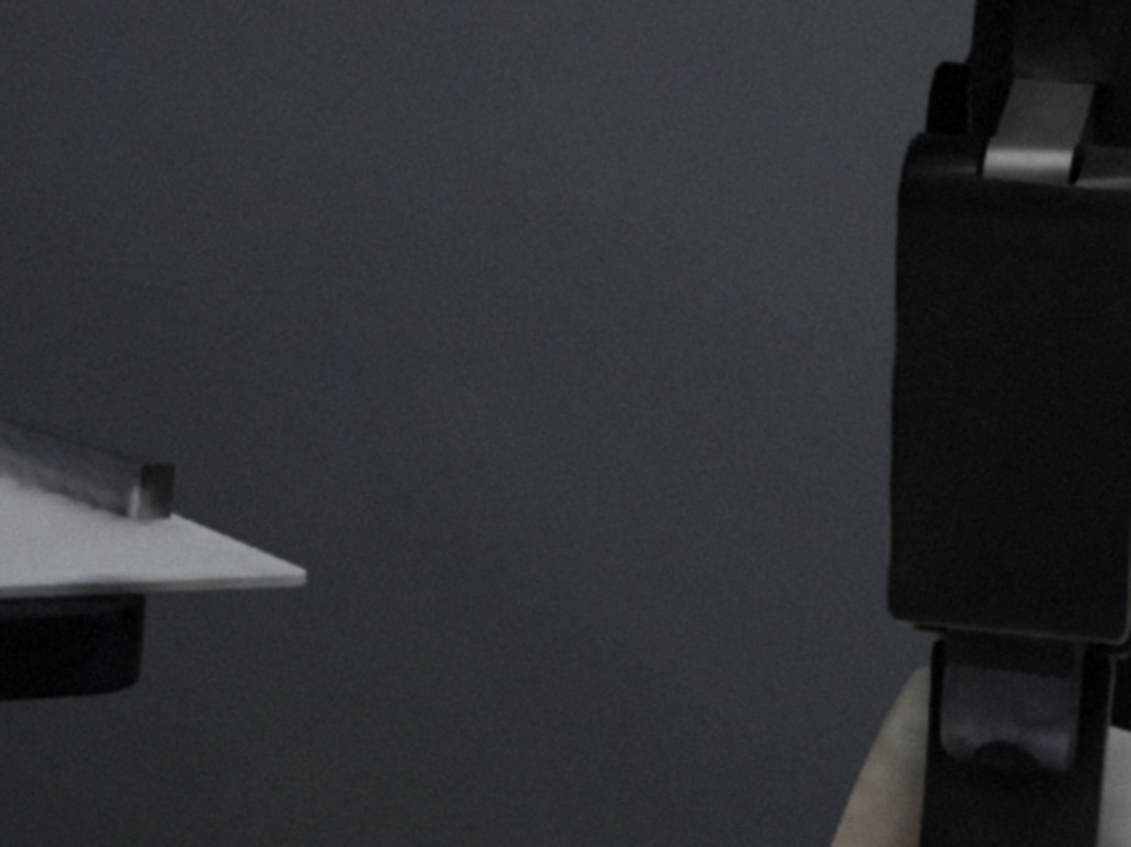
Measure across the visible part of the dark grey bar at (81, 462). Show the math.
Physical size: about 1.5 cm
Edge pixels: (71, 498), (90, 436)
Size in the image = sqrt((90 - 71)^2 + (498 - 436)^2) = 65 px
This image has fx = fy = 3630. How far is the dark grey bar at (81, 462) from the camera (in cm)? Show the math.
Depth = focal length * physical size / size in the image = 3630 * 1.5 / 65 = 83.8 cm
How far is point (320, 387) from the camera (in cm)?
157.3
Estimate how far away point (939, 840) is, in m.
0.440
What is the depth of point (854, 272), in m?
1.553
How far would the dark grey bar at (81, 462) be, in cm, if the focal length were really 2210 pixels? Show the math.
Depth = focal length * physical size / size in the image = 2210 * 1.5 / 65 = 51.0 cm
